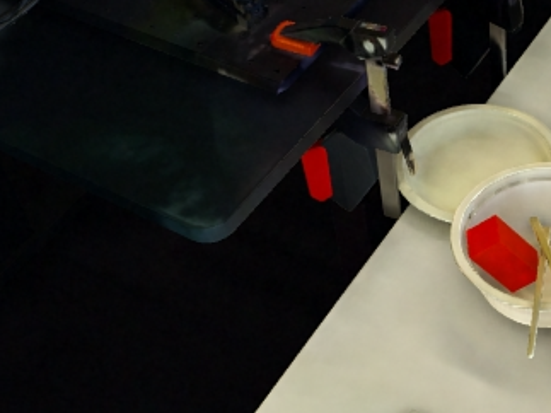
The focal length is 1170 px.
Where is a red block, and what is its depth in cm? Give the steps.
Position in the image: (517, 256)
Edge pixels: (486, 273), (518, 235)
Apparent size = sqrt((518 - 486)**2 + (273 - 235)**2) = 50 px
Actual size ~ 4.0 cm
Depth = focal length * actual size / apparent size = 1170 * 4.0 / 50 = 93.6 cm
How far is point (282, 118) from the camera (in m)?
0.91
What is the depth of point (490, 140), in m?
1.07
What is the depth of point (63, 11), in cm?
101.8
